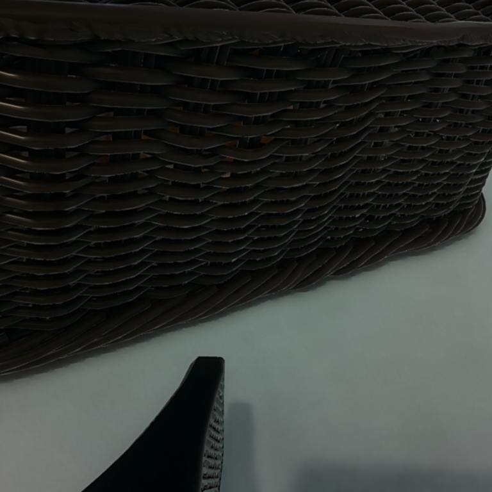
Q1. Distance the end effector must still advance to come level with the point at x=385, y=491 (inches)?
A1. 1.1 inches forward.

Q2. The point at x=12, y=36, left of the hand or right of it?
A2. Left, I think.

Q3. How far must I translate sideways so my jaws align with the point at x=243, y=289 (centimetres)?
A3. 4.3 centimetres to the left.

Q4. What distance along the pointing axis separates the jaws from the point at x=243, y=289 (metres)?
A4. I'd say 0.070 metres.

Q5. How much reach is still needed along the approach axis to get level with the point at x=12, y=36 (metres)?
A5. Estimated 0.007 metres.

